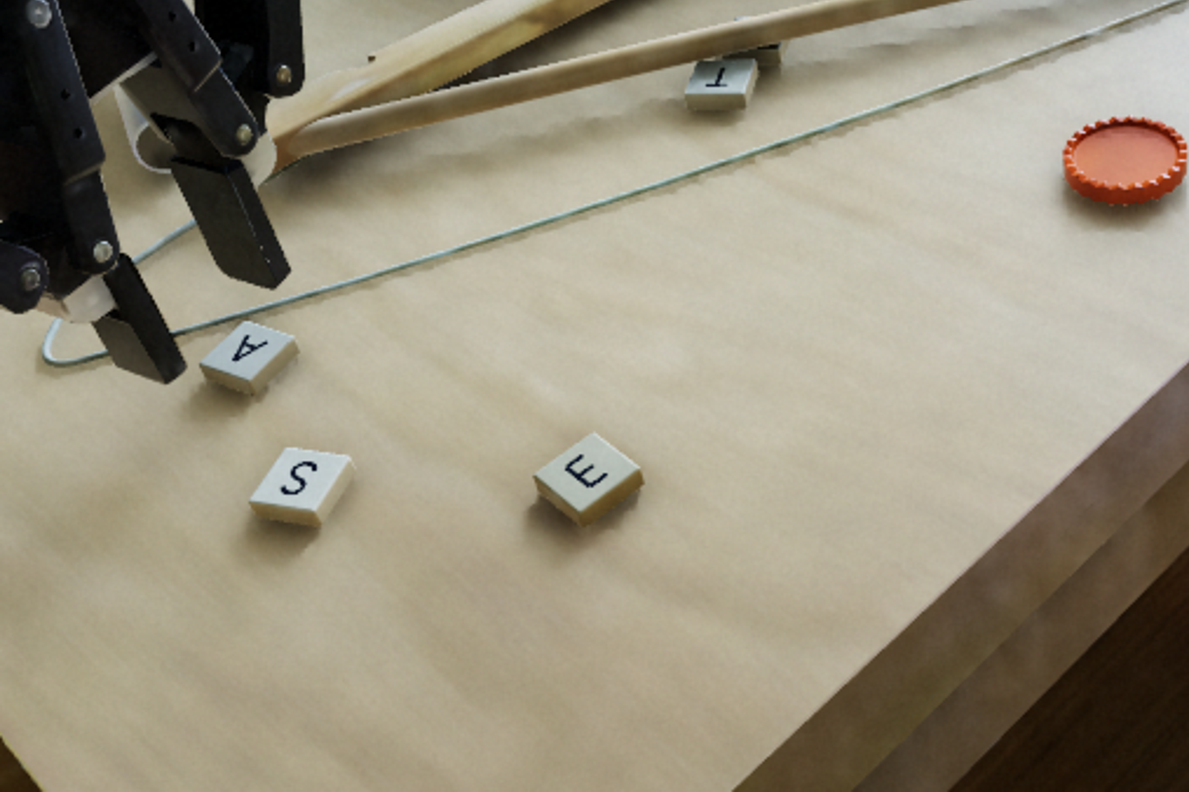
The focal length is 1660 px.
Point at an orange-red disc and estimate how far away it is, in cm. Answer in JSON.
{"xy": [1119, 153], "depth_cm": 45.2}
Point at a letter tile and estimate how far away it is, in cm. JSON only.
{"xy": [242, 364], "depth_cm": 44.2}
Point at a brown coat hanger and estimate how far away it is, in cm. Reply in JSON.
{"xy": [542, 5], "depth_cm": 53.8}
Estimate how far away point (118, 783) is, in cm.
35.5
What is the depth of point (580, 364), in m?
0.43
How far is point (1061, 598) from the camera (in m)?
0.44
